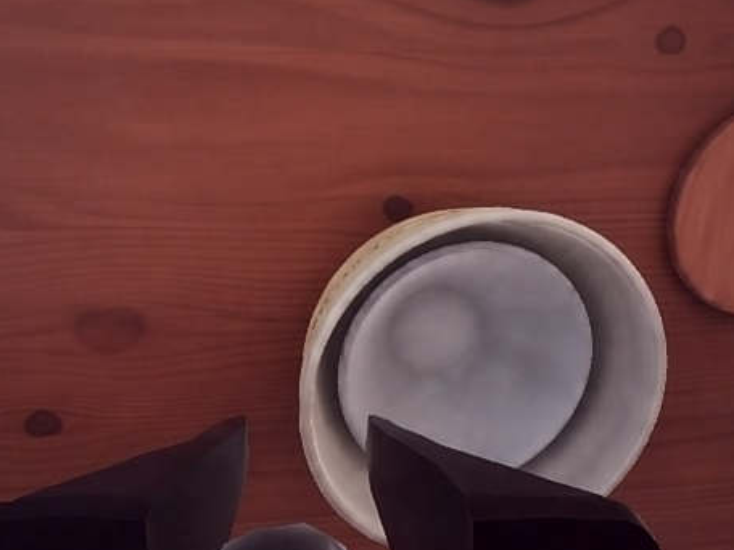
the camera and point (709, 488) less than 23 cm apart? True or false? false
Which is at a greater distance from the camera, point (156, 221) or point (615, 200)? point (615, 200)
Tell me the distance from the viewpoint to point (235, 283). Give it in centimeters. 23.6
